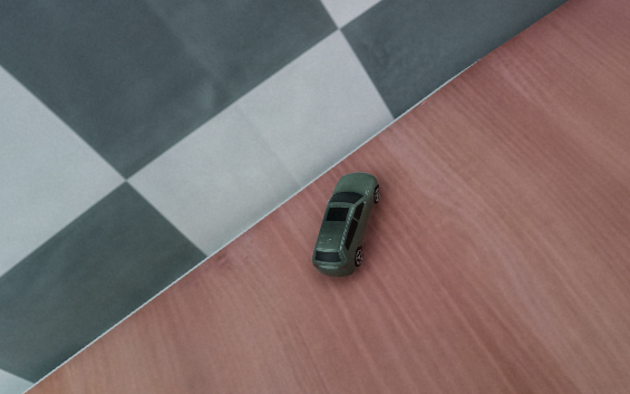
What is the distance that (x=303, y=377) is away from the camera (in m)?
0.365

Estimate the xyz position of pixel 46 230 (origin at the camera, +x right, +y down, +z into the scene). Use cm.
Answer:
(-16.0, 2.0, 40.3)

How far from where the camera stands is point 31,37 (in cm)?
34.6

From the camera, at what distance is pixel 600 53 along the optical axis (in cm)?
38.7

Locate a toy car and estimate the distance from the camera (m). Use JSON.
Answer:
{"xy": [362, 192], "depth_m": 0.394}

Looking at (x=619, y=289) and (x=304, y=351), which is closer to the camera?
(x=619, y=289)

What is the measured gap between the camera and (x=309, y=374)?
364 mm

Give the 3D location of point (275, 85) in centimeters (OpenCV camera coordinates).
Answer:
(-2.3, -6.7, 40.2)

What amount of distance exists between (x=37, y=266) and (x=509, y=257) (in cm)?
28.1

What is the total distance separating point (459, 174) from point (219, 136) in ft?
0.478

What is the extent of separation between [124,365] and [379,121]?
0.228 m

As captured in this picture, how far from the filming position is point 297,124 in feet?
1.378

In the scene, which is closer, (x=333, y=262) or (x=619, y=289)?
(x=619, y=289)

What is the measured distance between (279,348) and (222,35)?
180 millimetres

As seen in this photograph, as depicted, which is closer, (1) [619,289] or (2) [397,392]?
(1) [619,289]

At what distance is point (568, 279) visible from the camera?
325 millimetres

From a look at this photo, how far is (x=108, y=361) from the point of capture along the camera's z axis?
440 mm

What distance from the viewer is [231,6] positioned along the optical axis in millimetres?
367
